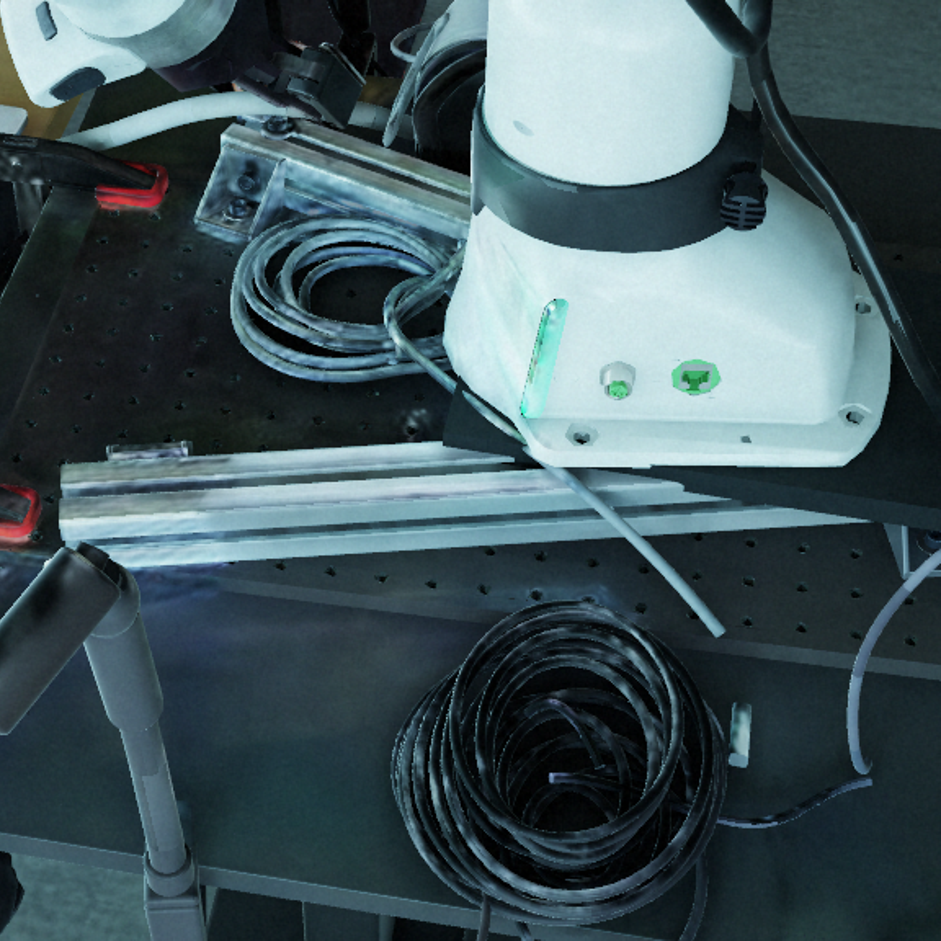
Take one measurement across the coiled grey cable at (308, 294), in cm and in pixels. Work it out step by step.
Real size ~ 10.9 cm
Opposite edges: (232, 287), (426, 307)
Apparent size = sqrt((426 - 232)**2 + (307 - 287)**2) = 195 px
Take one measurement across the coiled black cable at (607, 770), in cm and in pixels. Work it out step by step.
Real size ~ 14.7 cm
Opposite edges: (392, 770), (726, 770)
Apparent size = 726 - 392 = 334 px
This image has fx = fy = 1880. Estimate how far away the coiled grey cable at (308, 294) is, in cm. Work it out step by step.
Distance = focal length * real size / apparent size = 1880 * 10.9 / 195 = 105.1 cm
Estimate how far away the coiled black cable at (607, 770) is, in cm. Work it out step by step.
Distance = focal length * real size / apparent size = 1880 * 14.7 / 334 = 82.7 cm
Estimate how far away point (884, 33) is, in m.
2.509
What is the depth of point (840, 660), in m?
0.891
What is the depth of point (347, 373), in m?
1.004
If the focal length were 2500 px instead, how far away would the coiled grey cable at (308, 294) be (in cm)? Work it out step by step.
Distance = focal length * real size / apparent size = 2500 * 10.9 / 195 = 139.7 cm
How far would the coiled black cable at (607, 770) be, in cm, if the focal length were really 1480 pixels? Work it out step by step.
Distance = focal length * real size / apparent size = 1480 * 14.7 / 334 = 65.1 cm
